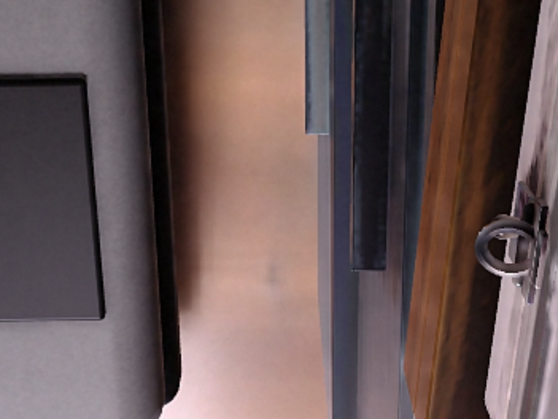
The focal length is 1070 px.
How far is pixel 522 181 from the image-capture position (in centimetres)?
23.6

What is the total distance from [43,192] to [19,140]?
44 millimetres

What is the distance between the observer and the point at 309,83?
58.1 cm

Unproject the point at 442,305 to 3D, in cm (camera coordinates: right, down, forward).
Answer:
(3.9, 2.3, 25.6)

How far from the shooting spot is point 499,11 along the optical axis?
0.763 ft

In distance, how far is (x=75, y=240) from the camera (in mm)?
836

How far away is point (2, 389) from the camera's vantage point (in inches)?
35.03

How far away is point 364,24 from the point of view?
37.7 centimetres

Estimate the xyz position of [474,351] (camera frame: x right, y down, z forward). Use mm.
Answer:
(48, 35, 260)

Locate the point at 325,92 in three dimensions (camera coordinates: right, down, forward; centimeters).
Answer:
(2.5, -6.3, 58.2)

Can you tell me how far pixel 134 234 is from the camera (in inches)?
33.66

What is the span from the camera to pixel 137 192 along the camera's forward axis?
33.38 inches

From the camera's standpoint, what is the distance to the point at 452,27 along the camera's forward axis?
0.263 m
